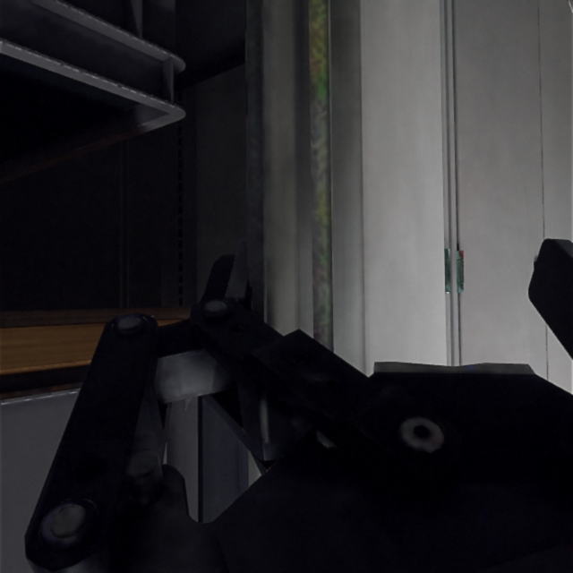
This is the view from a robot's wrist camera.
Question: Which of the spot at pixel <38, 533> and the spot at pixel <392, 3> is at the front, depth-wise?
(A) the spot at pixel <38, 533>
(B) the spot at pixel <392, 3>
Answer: A

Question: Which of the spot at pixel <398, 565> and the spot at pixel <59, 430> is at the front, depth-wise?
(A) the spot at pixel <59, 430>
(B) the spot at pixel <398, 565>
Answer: B

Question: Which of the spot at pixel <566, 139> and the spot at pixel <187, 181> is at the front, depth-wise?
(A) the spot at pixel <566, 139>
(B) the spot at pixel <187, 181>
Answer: B

